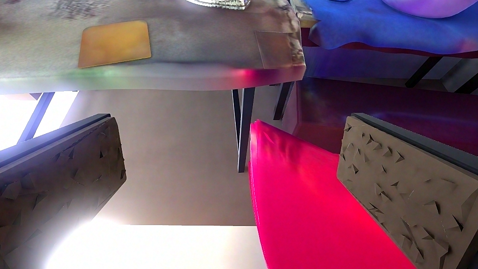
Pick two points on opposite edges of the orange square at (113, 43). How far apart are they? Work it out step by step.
Actual size ≈ 15.5 cm
Edge pixels: (80, 48), (148, 38)
Size in pixels = √((148 - 80)² + (48 - 38)²) = 69 px
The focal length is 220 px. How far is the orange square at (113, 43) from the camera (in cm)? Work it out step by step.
Depth = focal length · actual size / size in pixels = 220 · 15.5 / 69 = 49.4 cm
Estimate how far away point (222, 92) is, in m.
1.444
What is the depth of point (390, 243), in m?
0.350
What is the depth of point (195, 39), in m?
0.539
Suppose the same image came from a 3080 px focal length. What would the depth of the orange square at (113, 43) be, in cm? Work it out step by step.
Depth = focal length · actual size / size in pixels = 3080 · 15.5 / 69 = 691.9 cm
